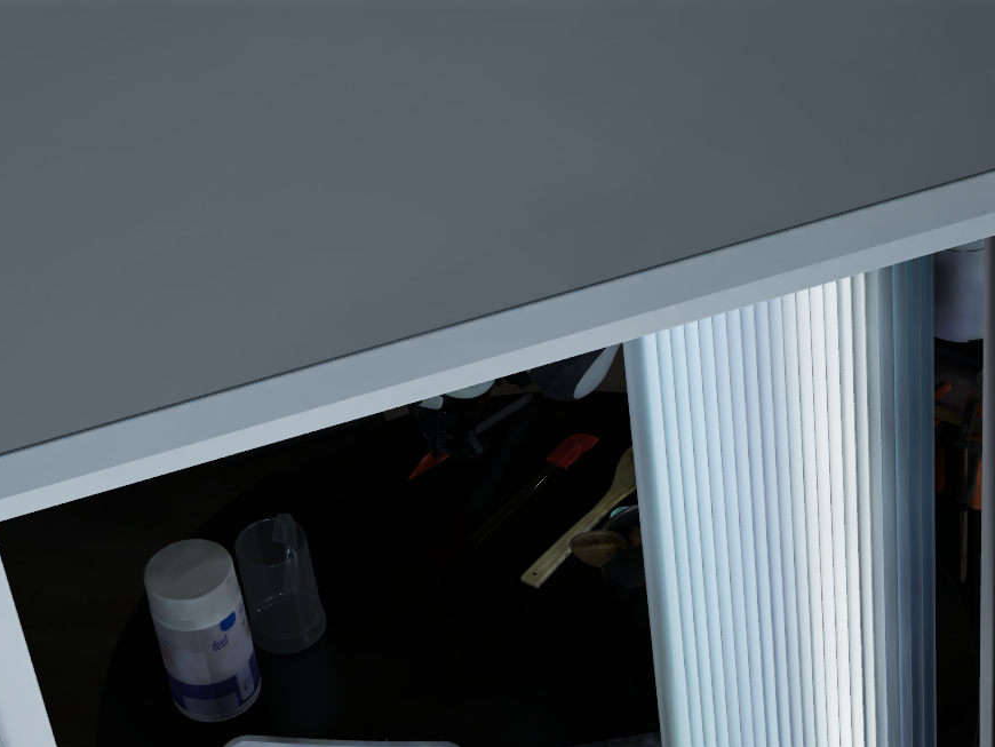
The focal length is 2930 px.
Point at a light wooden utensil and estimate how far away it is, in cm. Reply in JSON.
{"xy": [622, 489], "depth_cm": 373.9}
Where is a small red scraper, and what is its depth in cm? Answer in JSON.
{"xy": [562, 455], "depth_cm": 379.5}
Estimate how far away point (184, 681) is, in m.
3.491
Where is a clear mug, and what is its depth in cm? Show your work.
Position in the image: (283, 608)
Edge pixels: (261, 519), (294, 651)
Size in pixels = √((294 − 261)² + (651 − 519)²) = 136 px
Actual size ≈ 16.9 cm
Depth = focal length × actual size / size in pixels = 2930 × 16.9 / 136 = 364.1 cm
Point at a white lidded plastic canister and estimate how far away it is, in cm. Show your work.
Position in the image: (186, 574)
Edge pixels: (180, 541), (225, 719)
Size in pixels = √((225 − 180)² + (719 − 541)²) = 184 px
Actual size ≈ 22.9 cm
Depth = focal length × actual size / size in pixels = 2930 × 22.9 / 184 = 364.7 cm
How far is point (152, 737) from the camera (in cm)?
352.8
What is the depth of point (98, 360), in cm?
182.7
